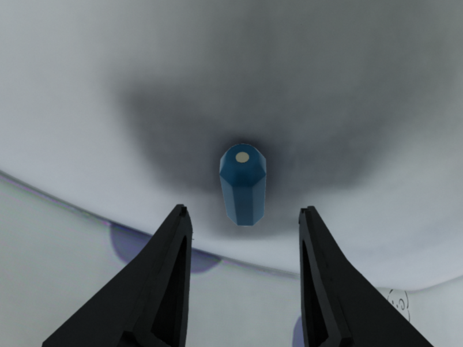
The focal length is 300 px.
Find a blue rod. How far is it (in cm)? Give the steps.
Position in the image: (251, 189)
Endpoints: (221, 185), (265, 185)
Size in pixels = 265 - 221 = 44 px
Actual size ≈ 1.8 cm
Distance from the camera = focal length · actual size / size in pixels = 300 · 1.8 / 44 = 12.3 cm
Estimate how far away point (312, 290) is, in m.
0.108
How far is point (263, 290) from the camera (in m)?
0.253
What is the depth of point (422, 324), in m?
0.417
